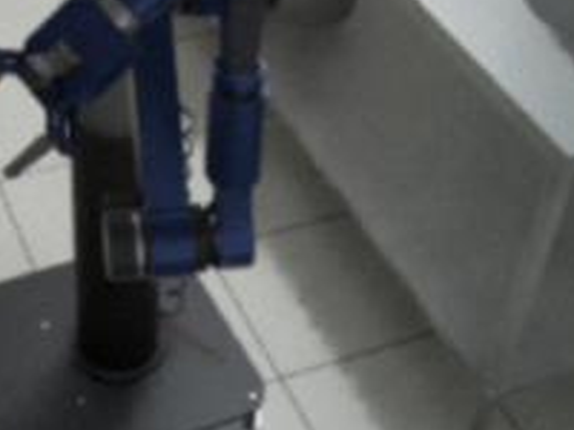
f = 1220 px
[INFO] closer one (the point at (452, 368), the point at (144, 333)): point at (144, 333)
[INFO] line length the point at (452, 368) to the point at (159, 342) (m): 0.82
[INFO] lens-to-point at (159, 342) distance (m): 2.38
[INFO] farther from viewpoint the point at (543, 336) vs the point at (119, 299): point at (543, 336)
